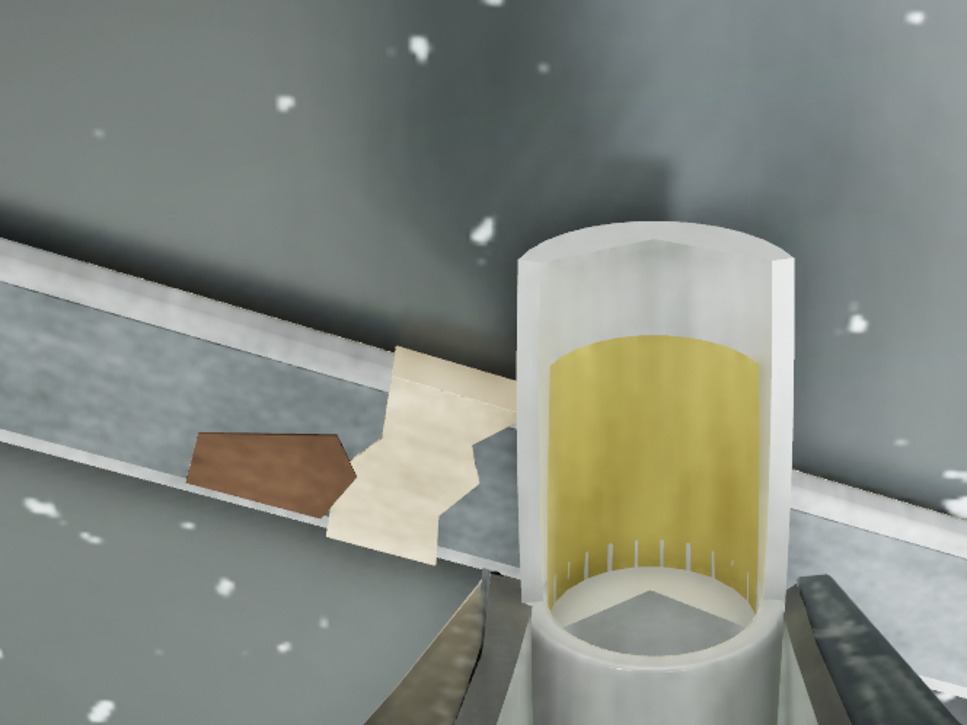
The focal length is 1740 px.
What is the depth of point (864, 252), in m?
0.156
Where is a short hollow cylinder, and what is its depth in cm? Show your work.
Location: (625, 651)
Edge pixels: (521, 593), (786, 593)
Size in pixels = 786 - 521 = 265 px
True size ≈ 2.1 cm
Distance = focal length · true size / size in pixels = 1740 · 2.1 / 265 = 13.8 cm
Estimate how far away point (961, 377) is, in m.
0.164
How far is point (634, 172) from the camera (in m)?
0.150
